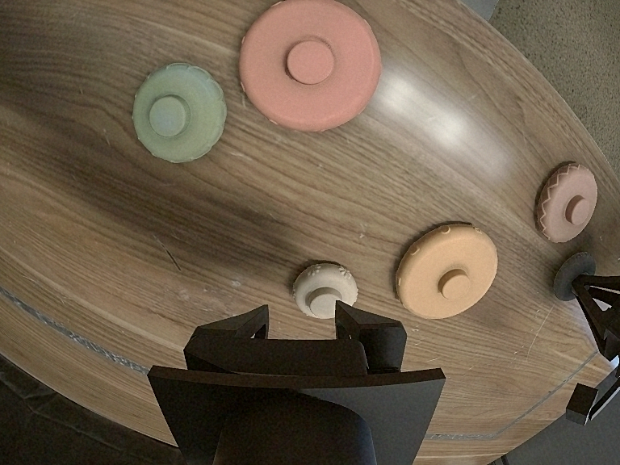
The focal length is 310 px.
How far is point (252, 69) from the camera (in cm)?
15.9
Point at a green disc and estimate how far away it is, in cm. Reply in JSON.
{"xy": [178, 94], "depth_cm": 16.3}
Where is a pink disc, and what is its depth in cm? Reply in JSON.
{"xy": [568, 197], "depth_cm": 19.5}
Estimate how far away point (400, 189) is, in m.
0.21
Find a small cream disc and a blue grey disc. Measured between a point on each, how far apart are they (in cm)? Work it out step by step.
Small cream disc: pixel (320, 290), depth ≈ 23.0 cm
Blue grey disc: pixel (567, 274), depth ≈ 23.5 cm
Offset in the image plane ≈ 25.4 cm
Depth offset = 23.5 − 23.0 = 0.5 cm
Total distance = √(offset in the image plane² + depth offset²) = √(25.4² + 0.5²) = 25.4 cm
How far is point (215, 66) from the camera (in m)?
0.17
